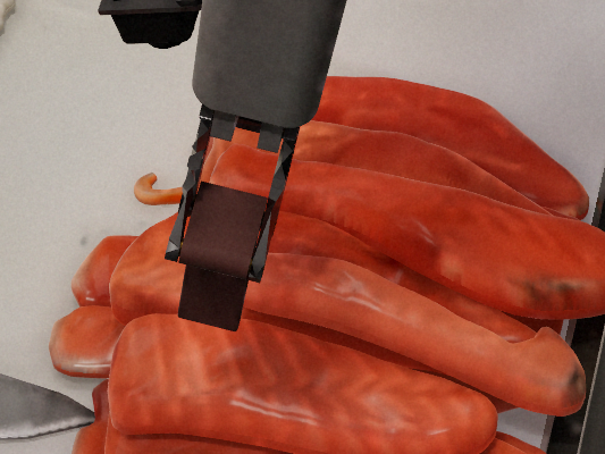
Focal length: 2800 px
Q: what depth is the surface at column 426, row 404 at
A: 1.01 m.
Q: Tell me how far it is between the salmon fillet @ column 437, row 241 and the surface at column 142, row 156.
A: 0.16 m.
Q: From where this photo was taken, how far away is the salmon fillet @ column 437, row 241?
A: 1.03 m.
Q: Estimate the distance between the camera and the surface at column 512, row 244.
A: 1.04 m.
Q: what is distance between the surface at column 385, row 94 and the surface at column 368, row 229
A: 0.10 m.
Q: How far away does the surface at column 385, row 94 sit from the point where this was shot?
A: 1.12 m.
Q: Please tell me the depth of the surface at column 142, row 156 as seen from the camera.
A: 1.13 m.
